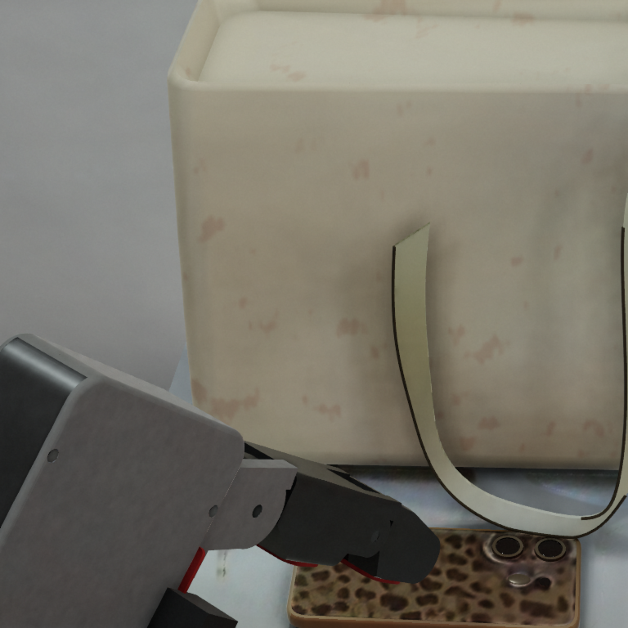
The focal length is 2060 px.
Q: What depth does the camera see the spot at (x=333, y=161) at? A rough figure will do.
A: 42 inches.
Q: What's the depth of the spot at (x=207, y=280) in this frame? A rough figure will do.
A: 43 inches.
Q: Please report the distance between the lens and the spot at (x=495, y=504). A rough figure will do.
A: 44 inches.
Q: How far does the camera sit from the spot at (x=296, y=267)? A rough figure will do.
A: 43 inches.
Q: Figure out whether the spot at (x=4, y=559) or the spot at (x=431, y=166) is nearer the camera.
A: The spot at (x=4, y=559).
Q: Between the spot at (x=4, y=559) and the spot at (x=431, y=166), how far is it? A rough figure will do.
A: 16 inches.
